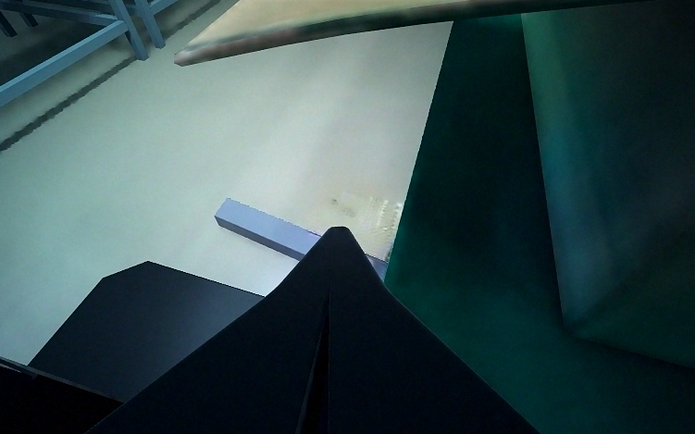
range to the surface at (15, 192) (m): 1.15
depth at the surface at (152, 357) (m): 0.58
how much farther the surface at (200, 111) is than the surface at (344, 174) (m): 0.24
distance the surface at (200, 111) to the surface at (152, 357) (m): 1.15
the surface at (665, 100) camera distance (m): 0.10
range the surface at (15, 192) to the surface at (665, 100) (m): 1.62
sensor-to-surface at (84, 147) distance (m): 1.29
